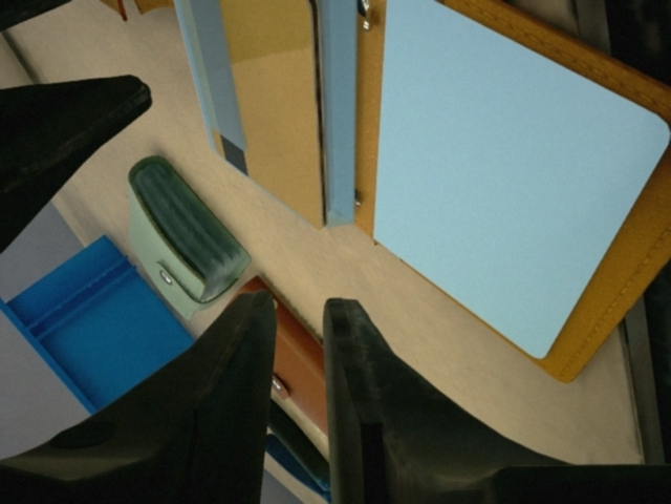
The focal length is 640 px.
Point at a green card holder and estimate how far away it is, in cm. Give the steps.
Location: (187, 227)
Edges: (127, 185), (224, 295)
Size in the image = √((224 − 127)² + (295 − 185)²) = 147 px
Real size ≈ 8.3 cm
Distance = focal length × real size ÷ size in the image = 640 × 8.3 ÷ 147 = 36.1 cm
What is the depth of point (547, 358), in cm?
18.6
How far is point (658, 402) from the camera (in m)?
0.184
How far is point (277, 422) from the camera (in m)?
0.504
